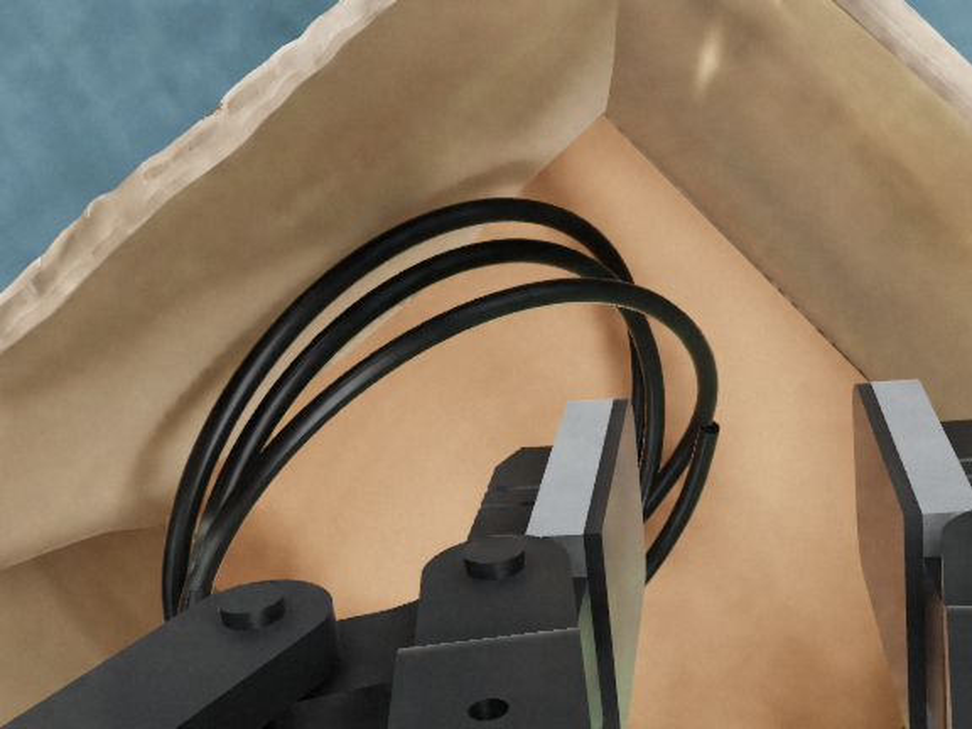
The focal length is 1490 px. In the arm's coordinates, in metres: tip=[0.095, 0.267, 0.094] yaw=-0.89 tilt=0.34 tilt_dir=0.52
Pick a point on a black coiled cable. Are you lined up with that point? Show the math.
Black coiled cable: at (233, 480)
Going straight down, the gripper lands at: (703, 451)
Error right in the image ~ -0.069 m
Error up in the image ~ 0.003 m
Image right, in the arm's axes = (cos(yaw), sin(yaw)) = (cos(-0.89), sin(-0.89)) = (0.629, -0.777)
Image up, in the arm's axes = (-sin(yaw), cos(yaw)) = (0.777, 0.629)
Move = error right * image right + error up * image up = -0.069 * (0.629, -0.777) + 0.003 * (0.777, 0.629) = (-0.041, 0.056) m
Target = tip + move = (0.095, 0.267) + (-0.041, 0.056) = (0.054, 0.323) m
Distance to move = sqrt((-0.041)**2 + 0.056**2) = 0.069 m
Lined up (within 0.02 m)? 0.069 >= 0.02, so no
